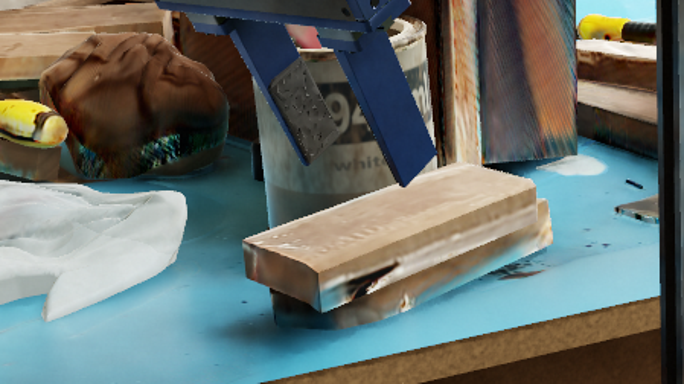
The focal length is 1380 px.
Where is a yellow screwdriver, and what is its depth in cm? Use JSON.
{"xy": [28, 116], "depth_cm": 93.6}
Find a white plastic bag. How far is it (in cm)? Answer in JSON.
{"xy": [104, 233], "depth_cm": 77.6}
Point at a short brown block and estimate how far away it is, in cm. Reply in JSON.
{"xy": [279, 256], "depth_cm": 66.1}
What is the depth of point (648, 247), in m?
0.778
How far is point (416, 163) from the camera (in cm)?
66.5
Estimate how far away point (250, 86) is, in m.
1.016
